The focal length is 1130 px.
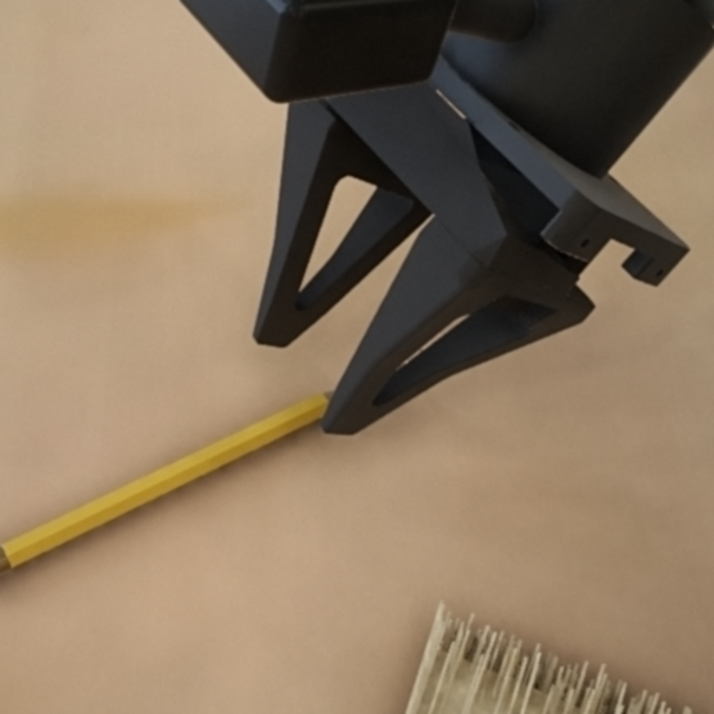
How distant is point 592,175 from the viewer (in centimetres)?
28.8

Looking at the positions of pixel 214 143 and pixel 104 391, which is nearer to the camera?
pixel 104 391

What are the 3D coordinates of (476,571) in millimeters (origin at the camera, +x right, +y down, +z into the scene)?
(34, 62, 325)

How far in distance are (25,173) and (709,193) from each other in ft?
0.84

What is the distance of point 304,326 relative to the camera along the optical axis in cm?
34.6

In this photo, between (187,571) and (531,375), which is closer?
(187,571)

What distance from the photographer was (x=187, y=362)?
366mm

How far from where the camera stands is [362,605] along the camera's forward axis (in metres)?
0.32

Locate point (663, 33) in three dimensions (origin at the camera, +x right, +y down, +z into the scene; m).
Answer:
(0.072, -0.076, 0.265)

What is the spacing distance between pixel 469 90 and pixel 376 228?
7.8cm

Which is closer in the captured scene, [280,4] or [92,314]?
[280,4]

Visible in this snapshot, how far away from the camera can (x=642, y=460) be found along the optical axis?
1.158ft

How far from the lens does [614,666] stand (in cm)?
31.0

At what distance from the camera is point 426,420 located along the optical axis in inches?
14.08

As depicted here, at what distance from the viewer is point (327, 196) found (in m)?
0.31

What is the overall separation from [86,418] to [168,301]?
0.05 meters
